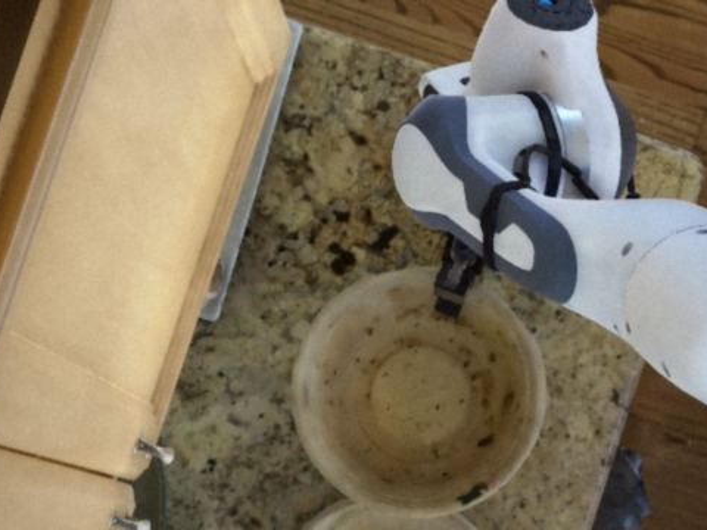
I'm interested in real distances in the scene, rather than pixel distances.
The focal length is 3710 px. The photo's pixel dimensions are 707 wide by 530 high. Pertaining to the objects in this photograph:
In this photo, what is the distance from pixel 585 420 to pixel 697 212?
1.999 ft

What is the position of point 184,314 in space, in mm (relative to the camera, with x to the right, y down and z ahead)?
(-120, 35, 2634)

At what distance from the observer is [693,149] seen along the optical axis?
410.3 cm

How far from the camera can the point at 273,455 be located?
10.421 ft

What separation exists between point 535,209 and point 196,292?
24.8 cm

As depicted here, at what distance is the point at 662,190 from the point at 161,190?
0.986m

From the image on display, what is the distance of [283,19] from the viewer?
258.1 centimetres

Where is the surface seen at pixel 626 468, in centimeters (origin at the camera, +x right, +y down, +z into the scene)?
(24.2, 18.1, 329.0)

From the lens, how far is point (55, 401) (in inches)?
79.43

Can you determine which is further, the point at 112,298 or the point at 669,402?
the point at 669,402

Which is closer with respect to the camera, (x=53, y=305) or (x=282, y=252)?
(x=53, y=305)

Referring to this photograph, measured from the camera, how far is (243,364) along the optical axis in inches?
125.34

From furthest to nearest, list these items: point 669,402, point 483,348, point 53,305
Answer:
point 669,402
point 483,348
point 53,305

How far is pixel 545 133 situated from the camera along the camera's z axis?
2.753 metres

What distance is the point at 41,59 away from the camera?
1.734m

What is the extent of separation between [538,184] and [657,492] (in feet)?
4.480

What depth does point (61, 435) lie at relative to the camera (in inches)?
82.40
